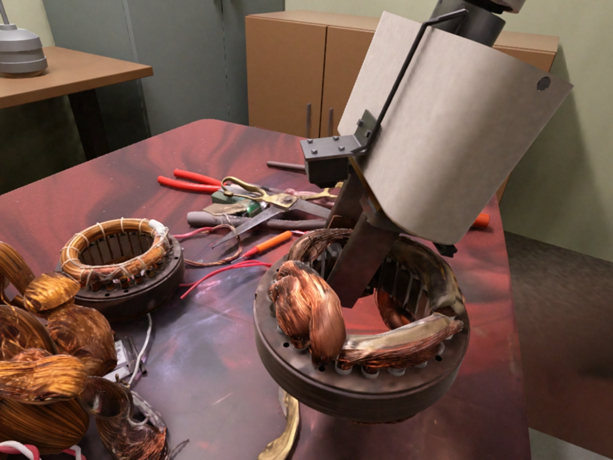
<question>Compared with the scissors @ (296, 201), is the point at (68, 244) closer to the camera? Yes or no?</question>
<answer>yes</answer>
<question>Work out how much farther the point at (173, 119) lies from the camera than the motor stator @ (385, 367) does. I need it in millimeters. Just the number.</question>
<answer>1321</answer>
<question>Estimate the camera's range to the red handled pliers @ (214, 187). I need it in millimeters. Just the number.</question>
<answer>589</answer>
